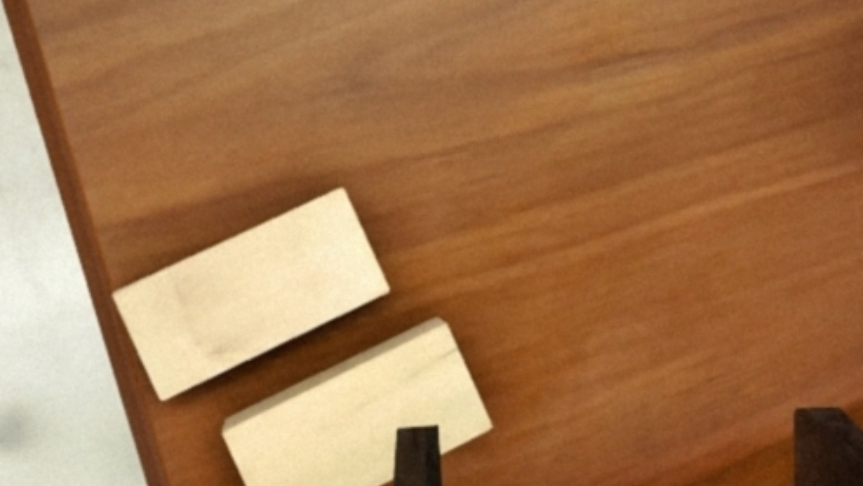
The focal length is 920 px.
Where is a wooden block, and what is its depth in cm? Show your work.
Position in the image: (277, 445)
Edges: (243, 481), (467, 372)
Span in pixels = √((467 - 243)² + (481 - 372)²) = 249 px
True span ≈ 5.9 cm
Distance = focal length · true span / span in pixels = 920 · 5.9 / 249 = 21.8 cm
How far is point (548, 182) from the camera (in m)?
0.250
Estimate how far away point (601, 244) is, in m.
0.251
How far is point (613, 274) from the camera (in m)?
0.251
